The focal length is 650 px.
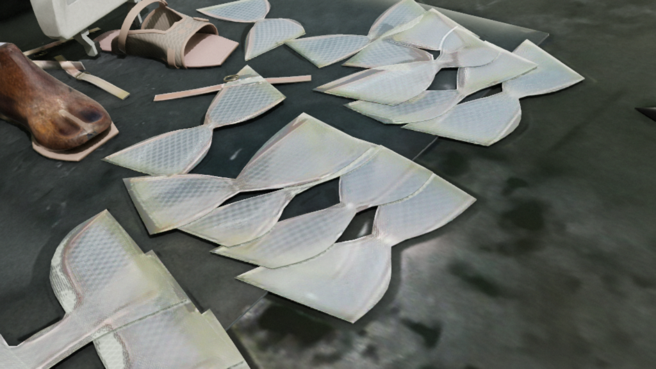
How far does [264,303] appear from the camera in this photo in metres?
0.529

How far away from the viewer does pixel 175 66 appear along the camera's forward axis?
2.867ft

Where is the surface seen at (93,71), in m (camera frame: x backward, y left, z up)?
(-0.911, 0.329, 0.159)

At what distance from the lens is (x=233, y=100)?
0.773m

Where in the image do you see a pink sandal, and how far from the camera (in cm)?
[164,29], 96.3 cm

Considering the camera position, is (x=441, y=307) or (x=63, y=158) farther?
(x=63, y=158)

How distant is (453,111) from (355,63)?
16.6 centimetres

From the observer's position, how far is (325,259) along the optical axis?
21.76 inches

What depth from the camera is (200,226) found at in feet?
1.986

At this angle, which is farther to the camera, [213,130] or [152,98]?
[152,98]

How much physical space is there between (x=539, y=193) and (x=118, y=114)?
50.8 cm

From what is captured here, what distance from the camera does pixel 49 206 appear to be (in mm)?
674

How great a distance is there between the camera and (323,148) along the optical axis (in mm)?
673

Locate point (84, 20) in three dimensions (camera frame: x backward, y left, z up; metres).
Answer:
(-0.890, 0.333, 0.224)

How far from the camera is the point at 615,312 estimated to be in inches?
18.56

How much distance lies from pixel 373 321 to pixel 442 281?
0.066 metres

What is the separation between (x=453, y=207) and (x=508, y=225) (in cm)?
5.1

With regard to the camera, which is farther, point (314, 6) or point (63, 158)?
point (314, 6)
